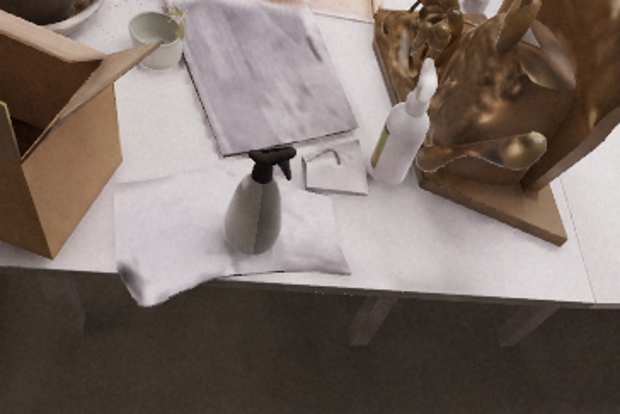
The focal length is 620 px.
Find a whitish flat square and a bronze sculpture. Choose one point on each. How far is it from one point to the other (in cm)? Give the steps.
Whitish flat square: at (321, 176), depth ~ 102.3 cm
Bronze sculpture: at (505, 126), depth ~ 99.4 cm
Difference across the image ~ 30.7 cm
Depth difference = 102.3 - 99.4 = 2.9 cm
Total distance = sqrt(difference across the image**2 + depth difference**2) = sqrt(30.7**2 + 2.9**2) = 30.8 cm
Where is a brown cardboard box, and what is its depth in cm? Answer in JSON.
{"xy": [14, 115], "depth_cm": 92.5}
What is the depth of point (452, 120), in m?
1.038
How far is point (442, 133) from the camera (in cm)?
104.7
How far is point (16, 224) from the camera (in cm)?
78.8
